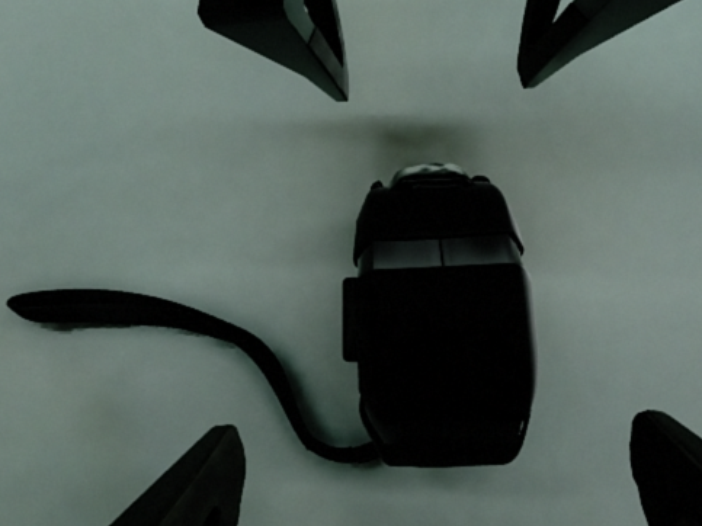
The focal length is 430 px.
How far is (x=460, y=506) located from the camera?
0.158 m

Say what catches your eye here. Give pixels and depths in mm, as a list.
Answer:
- black boxy gadget [433,340]: 93 mm

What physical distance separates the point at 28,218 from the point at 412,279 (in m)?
0.206

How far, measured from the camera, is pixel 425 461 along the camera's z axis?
0.110m

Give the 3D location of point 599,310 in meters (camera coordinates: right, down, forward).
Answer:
(0.100, 0.018, 0.168)

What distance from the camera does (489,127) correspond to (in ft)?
0.642

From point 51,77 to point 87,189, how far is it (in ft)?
0.254

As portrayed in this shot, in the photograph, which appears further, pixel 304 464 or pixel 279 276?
pixel 279 276

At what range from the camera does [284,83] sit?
0.217 m

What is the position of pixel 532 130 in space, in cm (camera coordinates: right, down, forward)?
(8.6, -6.3, 19.2)

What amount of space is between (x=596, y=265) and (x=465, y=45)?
12.5 cm

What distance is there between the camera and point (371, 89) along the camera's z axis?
209 millimetres

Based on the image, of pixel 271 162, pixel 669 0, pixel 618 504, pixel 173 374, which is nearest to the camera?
pixel 669 0

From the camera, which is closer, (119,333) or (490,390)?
(490,390)

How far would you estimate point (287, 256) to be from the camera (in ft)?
0.628

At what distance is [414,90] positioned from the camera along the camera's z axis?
206 millimetres

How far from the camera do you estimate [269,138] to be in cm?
20.9

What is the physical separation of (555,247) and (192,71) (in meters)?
0.201
